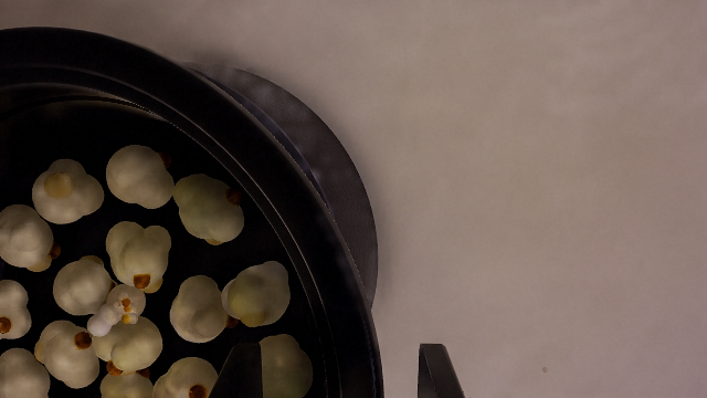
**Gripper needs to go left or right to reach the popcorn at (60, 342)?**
Compared with the jaws, the popcorn at (60, 342) is off to the left.

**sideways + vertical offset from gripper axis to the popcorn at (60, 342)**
Aligning the claw with the popcorn at (60, 342) in the gripper's own frame takes 9.3 cm left and 1.0 cm down.

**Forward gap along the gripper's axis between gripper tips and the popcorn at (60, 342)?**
Along where the gripper points, the separation between its tips and the popcorn at (60, 342) is 4.7 cm.

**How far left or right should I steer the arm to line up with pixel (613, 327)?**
The lateral move that lines the hand up with pixel (613, 327) is 9.8 cm right.

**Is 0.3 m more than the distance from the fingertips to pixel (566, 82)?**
yep

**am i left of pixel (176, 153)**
nope

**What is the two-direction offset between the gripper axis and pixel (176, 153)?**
The sideways and vertical offset from the gripper's axis to pixel (176, 153) is 5.3 cm left and 5.2 cm up.

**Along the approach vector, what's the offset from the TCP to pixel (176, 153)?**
For the fingertips to be even with pixel (176, 153), the arm must advance 5.2 cm.

